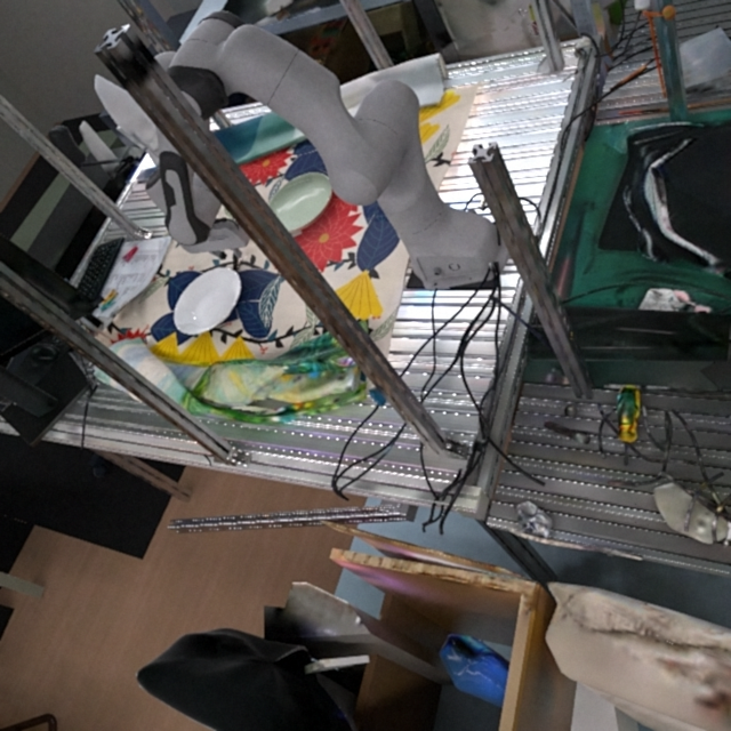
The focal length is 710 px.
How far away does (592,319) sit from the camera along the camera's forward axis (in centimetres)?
121.8

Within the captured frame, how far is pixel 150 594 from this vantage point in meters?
2.38

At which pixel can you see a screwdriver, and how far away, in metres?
(628,415), 1.167 metres

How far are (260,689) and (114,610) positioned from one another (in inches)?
54.00

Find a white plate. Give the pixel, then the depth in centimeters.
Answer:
[192,313], 181.6 centimeters

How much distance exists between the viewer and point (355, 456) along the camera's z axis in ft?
4.47

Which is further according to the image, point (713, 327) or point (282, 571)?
point (282, 571)

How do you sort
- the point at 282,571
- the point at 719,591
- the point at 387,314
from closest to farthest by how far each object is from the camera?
1. the point at 387,314
2. the point at 719,591
3. the point at 282,571

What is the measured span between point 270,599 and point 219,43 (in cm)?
158.1

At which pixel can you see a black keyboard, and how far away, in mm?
[104,257], 2136 mm

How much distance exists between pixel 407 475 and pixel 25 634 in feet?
6.44

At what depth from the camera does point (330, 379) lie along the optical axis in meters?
1.45

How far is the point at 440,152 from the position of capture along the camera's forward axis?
1716 millimetres

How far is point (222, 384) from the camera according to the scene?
1.54 metres

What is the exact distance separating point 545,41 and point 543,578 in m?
1.26

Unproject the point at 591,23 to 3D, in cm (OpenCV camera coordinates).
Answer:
(75.3, -114.2, 235.5)

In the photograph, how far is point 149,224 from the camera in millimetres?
2165

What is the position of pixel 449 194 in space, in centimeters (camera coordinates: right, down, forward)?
(19.3, -39.3, 162.4)

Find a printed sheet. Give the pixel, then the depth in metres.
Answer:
[122,284], 2.039 metres

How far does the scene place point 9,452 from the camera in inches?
123.97

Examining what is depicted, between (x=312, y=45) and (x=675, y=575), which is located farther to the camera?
(x=312, y=45)
